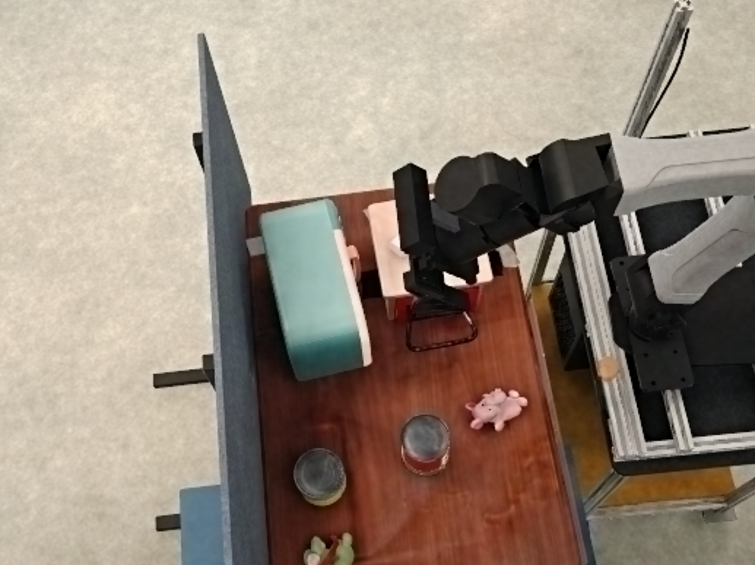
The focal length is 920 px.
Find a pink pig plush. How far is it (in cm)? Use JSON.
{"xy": [494, 402], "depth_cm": 122.5}
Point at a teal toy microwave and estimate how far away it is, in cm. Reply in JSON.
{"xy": [319, 323], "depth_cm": 116.3}
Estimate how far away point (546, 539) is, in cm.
117.9
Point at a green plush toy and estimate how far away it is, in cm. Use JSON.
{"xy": [319, 562], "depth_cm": 117.2}
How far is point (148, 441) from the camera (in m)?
1.951
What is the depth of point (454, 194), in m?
0.880
